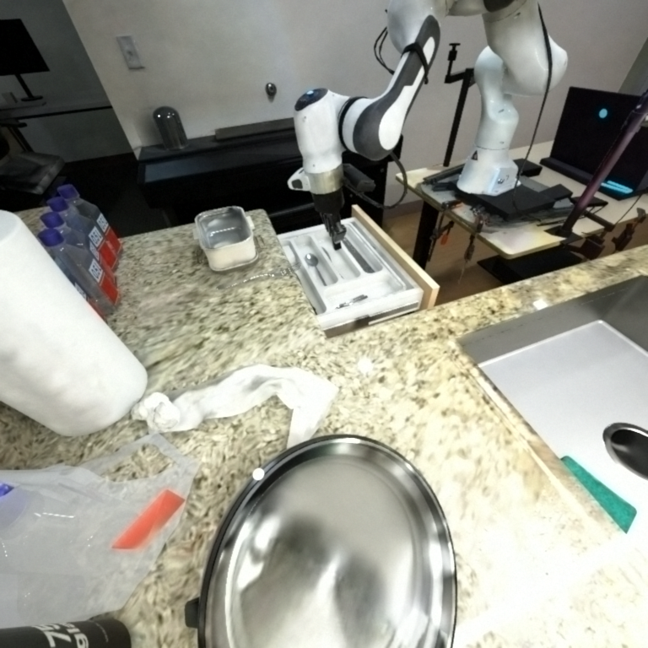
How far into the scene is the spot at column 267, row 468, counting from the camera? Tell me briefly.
About 25.9 cm.

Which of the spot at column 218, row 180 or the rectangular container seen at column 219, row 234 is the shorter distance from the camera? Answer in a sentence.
The rectangular container seen at column 219, row 234 sits closer.

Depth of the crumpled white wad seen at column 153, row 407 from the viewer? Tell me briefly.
43.5 cm or so.

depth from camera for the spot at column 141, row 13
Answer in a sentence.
The depth is 131.4 cm.

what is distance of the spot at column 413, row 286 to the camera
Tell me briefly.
Estimated at 74.4 cm.

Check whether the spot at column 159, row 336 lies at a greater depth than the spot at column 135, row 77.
no

